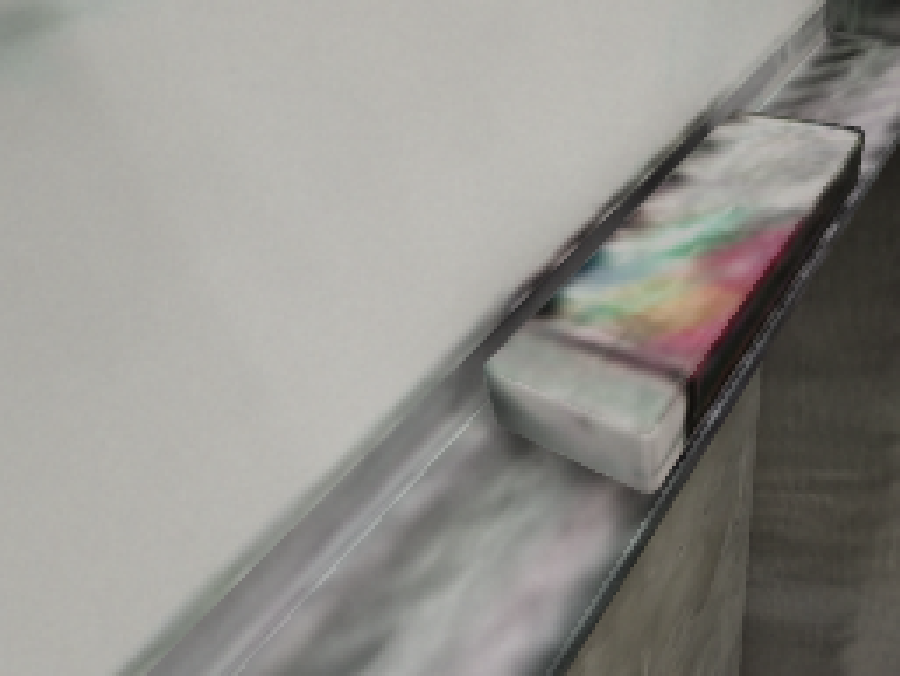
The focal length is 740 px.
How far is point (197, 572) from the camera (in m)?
0.132
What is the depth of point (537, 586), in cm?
15.5
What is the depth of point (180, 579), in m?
0.129
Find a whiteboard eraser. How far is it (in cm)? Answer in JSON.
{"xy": [733, 236], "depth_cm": 20.0}
